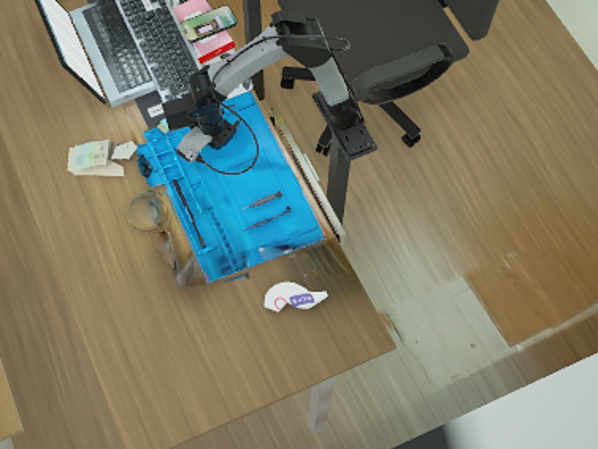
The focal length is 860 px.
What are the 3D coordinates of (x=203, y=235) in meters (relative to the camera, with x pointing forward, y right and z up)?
(2.050, -0.228, -0.027)

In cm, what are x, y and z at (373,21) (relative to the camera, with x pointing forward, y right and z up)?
(264.9, 22.7, 62.1)

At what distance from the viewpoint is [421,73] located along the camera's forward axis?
8.545ft

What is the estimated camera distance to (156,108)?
7.210 feet

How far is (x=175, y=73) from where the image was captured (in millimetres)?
2189

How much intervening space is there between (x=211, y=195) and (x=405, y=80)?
81.4 centimetres

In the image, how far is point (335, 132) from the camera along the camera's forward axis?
2156 mm

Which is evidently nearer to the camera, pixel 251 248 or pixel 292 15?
pixel 292 15

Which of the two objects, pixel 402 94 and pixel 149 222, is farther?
pixel 402 94

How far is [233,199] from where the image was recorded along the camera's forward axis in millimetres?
2092

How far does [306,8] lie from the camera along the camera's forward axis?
2.67 metres

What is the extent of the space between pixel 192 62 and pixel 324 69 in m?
0.47

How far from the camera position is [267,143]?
215.6cm

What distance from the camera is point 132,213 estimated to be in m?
2.07

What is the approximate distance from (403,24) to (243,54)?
0.99 metres

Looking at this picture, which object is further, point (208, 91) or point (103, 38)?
point (103, 38)

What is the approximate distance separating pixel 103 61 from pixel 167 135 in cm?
27.4

